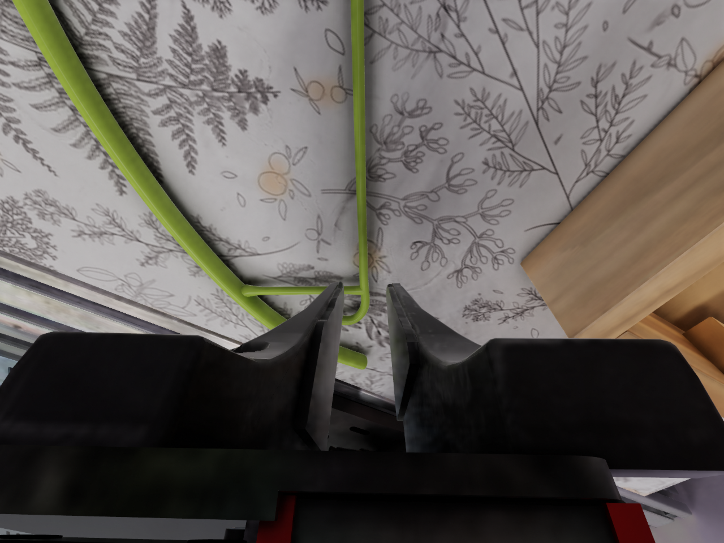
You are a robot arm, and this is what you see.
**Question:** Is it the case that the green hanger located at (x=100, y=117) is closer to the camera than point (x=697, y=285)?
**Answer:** Yes.

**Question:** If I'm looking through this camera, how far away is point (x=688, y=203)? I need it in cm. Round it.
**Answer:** Point (x=688, y=203) sits about 11 centimeters away.

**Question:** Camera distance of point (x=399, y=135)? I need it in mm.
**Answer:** I'd say 141 millimeters.

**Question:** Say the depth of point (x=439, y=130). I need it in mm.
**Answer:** Roughly 140 millimeters.

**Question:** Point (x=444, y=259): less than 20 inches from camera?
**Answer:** Yes.

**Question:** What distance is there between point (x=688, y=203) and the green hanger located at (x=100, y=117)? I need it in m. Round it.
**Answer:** They're about 0.21 meters apart.

